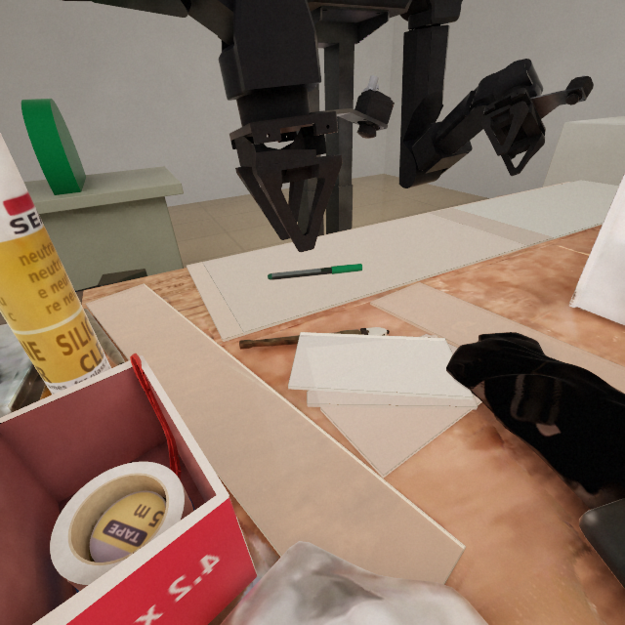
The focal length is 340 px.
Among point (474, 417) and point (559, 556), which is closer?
point (559, 556)

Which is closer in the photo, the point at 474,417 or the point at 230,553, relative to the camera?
the point at 230,553

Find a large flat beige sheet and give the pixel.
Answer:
[386, 260]

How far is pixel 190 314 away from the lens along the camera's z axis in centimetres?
43.7

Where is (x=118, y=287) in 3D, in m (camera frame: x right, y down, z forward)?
(-0.295, -0.038, 0.513)

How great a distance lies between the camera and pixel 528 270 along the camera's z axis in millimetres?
503

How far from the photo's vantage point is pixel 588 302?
398 millimetres

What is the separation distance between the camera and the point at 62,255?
5.057 ft

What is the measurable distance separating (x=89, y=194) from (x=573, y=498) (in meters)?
1.75

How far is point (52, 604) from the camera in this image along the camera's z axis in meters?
0.16

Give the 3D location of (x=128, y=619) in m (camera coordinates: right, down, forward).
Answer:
(-0.073, 0.121, 0.133)

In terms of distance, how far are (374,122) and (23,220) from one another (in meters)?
0.27

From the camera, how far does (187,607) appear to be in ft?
0.52

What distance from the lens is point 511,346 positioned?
315 mm

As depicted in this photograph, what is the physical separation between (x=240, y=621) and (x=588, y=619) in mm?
176

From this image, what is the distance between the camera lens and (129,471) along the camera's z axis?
7.32 inches

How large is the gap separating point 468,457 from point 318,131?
26.3 cm

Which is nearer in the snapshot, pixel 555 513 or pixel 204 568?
pixel 204 568
